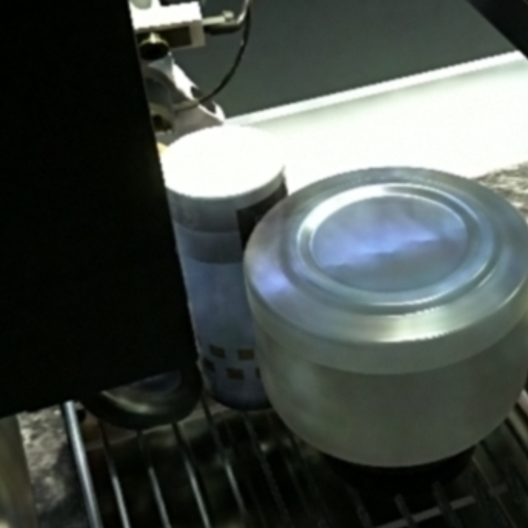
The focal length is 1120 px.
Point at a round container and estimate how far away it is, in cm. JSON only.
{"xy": [414, 300], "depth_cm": 58.2}
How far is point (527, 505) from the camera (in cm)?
74.7
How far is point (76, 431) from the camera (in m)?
0.602
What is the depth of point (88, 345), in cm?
26.3
